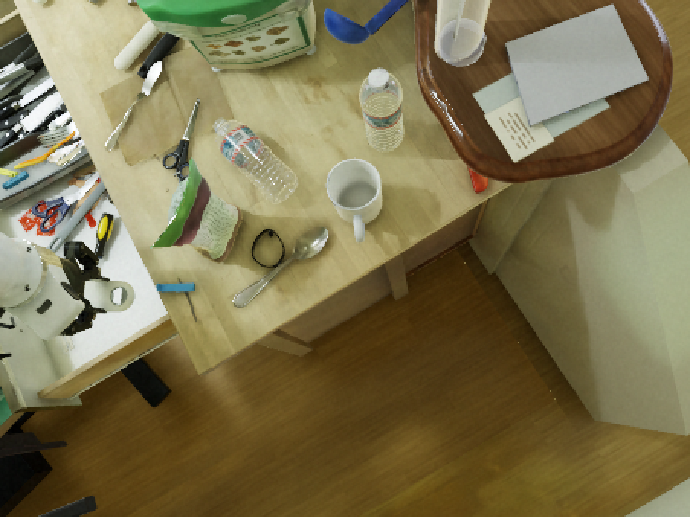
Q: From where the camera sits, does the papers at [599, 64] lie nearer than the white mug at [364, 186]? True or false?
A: true
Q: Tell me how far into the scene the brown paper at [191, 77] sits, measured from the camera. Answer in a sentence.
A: The brown paper at [191, 77] has a depth from the camera of 106.7 centimetres.
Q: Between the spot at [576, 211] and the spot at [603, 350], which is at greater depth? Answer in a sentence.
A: Looking at the spot at [576, 211] and the spot at [603, 350], the one further back is the spot at [603, 350].
